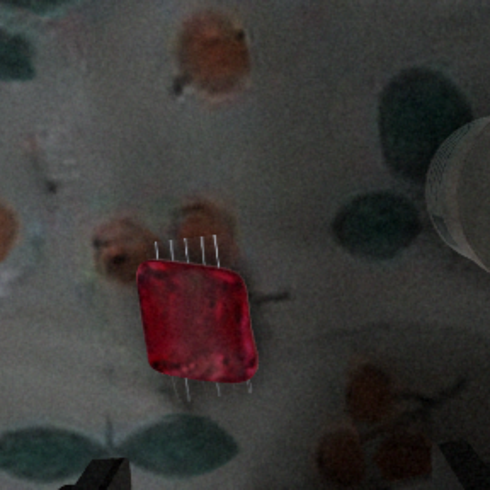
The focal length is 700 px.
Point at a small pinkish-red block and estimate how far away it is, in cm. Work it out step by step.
Location: (193, 290)
Edge pixels: (182, 238), (209, 397)
Size in the image = √((209 − 182)² + (397 − 238)²) = 161 px
Real size ≈ 5.4 cm
Distance from the camera = focal length × real size / size in the image = 700 × 5.4 / 161 = 23.5 cm
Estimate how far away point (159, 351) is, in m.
0.222
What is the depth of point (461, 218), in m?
0.180
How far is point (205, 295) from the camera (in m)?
0.220
